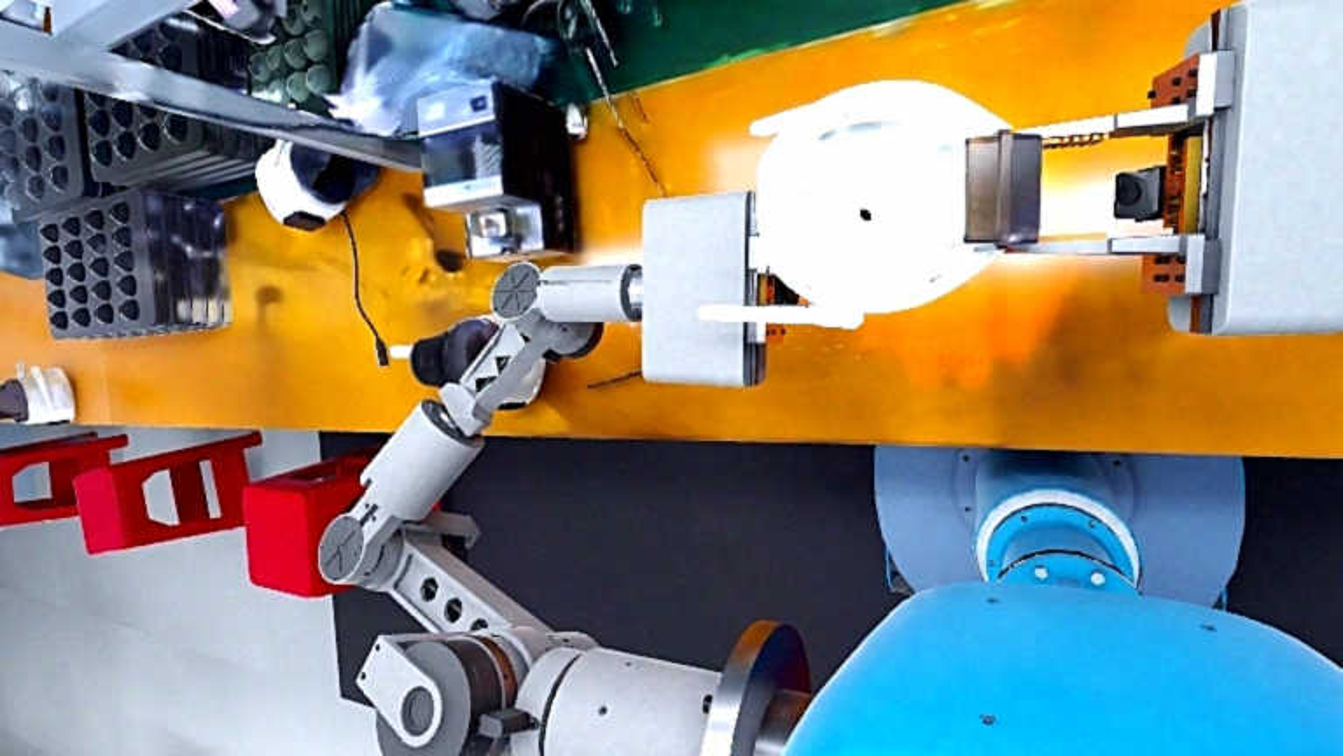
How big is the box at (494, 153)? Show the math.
Real size: about 21.4 cm
Edge pixels: (489, 77), (502, 262)
Apparent size = sqrt((502 - 489)^2 + (262 - 77)^2) = 185 px
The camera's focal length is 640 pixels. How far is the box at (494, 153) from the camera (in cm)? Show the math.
Depth = focal length * real size / apparent size = 640 * 21.4 / 185 = 74.0 cm
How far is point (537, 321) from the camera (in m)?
0.563
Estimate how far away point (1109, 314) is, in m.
0.575
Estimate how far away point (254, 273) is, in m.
1.167
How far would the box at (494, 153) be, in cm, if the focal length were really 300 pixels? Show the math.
Depth = focal length * real size / apparent size = 300 * 21.4 / 185 = 34.7 cm
